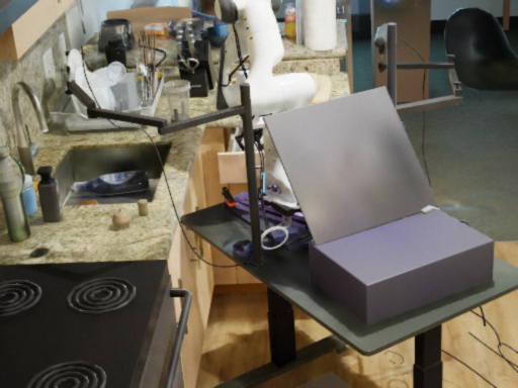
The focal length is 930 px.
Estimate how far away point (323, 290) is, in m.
2.593
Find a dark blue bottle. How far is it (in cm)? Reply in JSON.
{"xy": [139, 179], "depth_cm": 335.7}
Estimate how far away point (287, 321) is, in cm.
334.6
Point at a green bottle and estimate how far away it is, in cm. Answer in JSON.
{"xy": [7, 184], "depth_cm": 263.2}
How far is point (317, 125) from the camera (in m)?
2.701
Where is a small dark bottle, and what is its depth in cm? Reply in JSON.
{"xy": [46, 191], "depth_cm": 279.4}
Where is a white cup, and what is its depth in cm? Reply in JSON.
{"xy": [116, 66], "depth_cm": 355.5}
